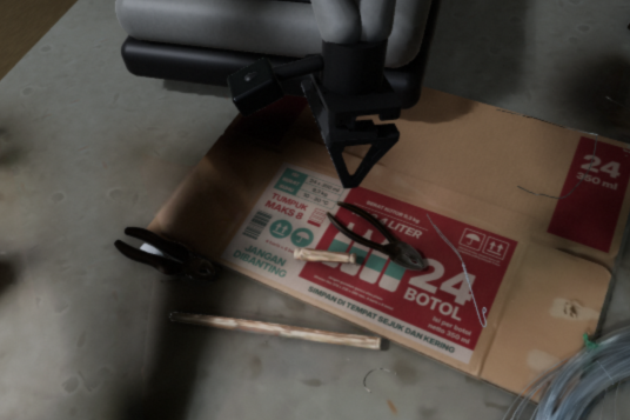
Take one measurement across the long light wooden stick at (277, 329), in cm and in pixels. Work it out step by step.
Real size ≈ 26.8 cm
Endpoints: (170, 316), (380, 343)
Size in pixels = sqrt((380 - 170)^2 + (343 - 316)^2) = 212 px
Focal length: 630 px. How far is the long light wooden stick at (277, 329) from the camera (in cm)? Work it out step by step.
Distance = focal length * real size / size in pixels = 630 * 26.8 / 212 = 79.6 cm
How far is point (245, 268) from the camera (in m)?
0.84
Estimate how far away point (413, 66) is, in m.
0.91
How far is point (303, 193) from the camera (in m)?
0.91
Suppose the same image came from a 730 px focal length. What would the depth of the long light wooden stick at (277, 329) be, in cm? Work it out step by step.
Distance = focal length * real size / size in pixels = 730 * 26.8 / 212 = 92.3 cm
